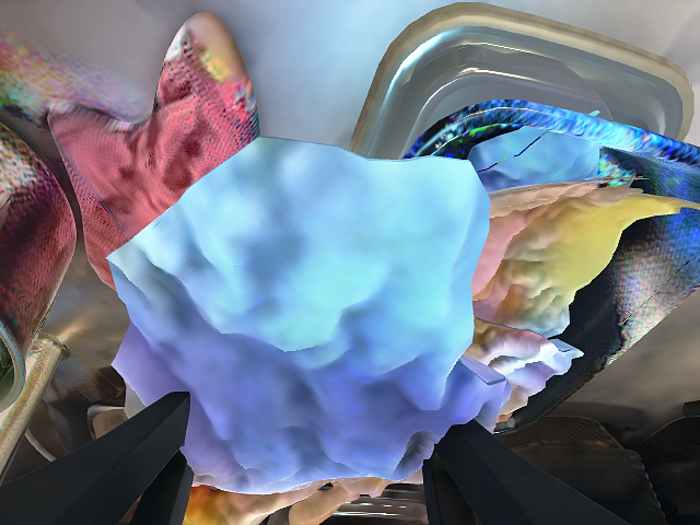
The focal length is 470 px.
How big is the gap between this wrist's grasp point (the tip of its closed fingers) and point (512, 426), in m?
0.204

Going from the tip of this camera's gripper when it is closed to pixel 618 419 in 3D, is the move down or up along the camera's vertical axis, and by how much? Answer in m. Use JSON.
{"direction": "down", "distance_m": 0.121}

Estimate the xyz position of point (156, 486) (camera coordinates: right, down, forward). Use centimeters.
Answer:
(-3.9, 4.5, 9.5)

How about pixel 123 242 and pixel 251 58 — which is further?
pixel 123 242

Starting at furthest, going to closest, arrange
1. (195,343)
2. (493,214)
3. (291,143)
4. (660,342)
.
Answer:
(660,342) → (493,214) → (195,343) → (291,143)

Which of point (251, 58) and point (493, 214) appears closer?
point (493, 214)

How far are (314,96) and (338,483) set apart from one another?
17.3 centimetres

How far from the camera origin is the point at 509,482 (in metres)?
0.069

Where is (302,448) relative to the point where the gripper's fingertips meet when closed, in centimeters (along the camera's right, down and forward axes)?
(-0.1, 0.6, -1.2)

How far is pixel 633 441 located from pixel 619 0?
0.469 metres

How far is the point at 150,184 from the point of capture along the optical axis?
0.234 metres

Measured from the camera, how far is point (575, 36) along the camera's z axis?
0.570ft

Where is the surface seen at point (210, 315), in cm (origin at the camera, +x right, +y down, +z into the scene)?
(-2.4, 0.9, 8.0)

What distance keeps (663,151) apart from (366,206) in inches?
5.25

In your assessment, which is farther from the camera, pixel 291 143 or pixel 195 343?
pixel 195 343

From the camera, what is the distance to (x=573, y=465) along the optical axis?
42.3 cm

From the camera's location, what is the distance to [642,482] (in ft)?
1.402

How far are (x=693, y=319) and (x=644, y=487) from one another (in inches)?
6.42

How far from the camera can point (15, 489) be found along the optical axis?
5.9 centimetres

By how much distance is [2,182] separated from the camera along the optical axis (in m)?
0.215

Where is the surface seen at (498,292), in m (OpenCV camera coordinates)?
(0.065, 0.013, 0.209)

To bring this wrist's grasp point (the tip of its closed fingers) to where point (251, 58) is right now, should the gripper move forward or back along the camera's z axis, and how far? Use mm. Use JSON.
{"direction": "forward", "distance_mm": 105}

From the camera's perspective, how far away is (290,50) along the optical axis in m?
0.217

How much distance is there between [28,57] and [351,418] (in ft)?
0.757

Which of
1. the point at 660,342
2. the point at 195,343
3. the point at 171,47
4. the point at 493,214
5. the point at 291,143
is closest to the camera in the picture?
the point at 291,143

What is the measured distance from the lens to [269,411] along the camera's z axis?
9.0 centimetres
